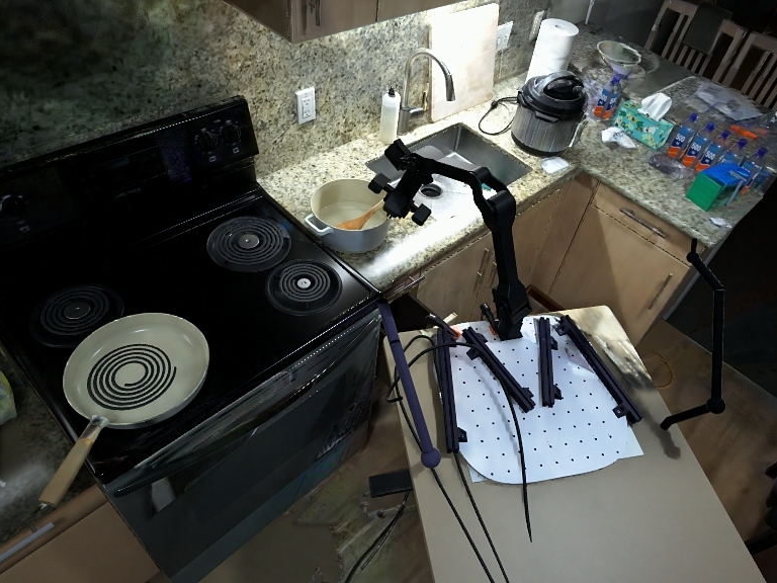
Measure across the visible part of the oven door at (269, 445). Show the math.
True span ≈ 74.9 cm
Endpoints: (134, 532), (374, 379)
Span in the image = √((374 − 134)² + (532 − 379)²) = 285 px
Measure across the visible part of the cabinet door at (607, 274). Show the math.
True span ≈ 46.0 cm
Endpoints: (569, 250), (662, 309)
Span in the image = √((662 − 569)² + (309 − 250)²) = 110 px
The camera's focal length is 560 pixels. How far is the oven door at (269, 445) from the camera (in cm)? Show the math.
Distance = focal length × true span / span in the image = 560 × 74.9 / 285 = 147.2 cm
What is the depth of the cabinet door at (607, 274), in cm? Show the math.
Distance = focal length × true span / span in the image = 560 × 46.0 / 110 = 234.2 cm
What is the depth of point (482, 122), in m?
2.28
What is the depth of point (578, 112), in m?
2.03
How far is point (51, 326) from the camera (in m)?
1.32
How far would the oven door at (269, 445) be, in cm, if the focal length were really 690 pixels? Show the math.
Distance = focal length × true span / span in the image = 690 × 74.9 / 285 = 181.3 cm
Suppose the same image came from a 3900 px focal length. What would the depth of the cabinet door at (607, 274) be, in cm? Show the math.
Distance = focal length × true span / span in the image = 3900 × 46.0 / 110 = 1630.9 cm
